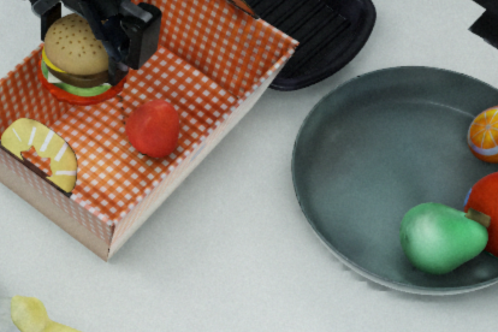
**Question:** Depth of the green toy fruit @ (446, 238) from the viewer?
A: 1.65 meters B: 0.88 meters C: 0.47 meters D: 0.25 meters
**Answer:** A

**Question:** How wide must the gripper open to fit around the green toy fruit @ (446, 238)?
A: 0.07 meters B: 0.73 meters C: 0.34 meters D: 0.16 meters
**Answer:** A

